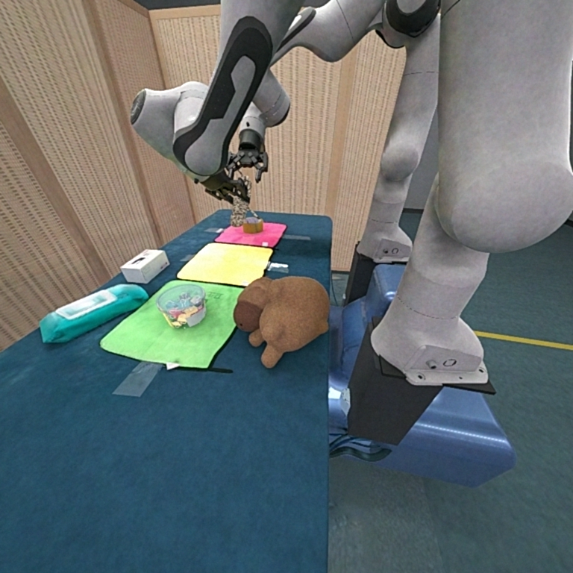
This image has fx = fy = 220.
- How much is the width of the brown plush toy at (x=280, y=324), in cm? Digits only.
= 18.8
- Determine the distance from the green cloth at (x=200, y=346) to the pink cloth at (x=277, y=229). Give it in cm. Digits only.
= 74.7
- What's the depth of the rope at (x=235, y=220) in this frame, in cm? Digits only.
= 69.4
